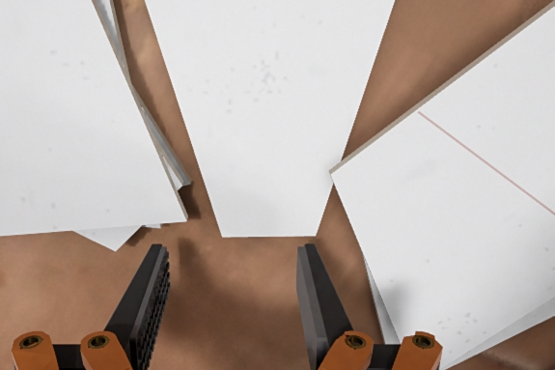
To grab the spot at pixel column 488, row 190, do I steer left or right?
right
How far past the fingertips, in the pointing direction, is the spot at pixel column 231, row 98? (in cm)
2.4
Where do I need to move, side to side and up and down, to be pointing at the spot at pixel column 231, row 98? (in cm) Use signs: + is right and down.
-0.1, -6.7
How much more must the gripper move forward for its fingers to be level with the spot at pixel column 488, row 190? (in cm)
1.9
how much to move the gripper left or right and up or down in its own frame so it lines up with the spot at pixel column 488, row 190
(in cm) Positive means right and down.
11.5, -2.6
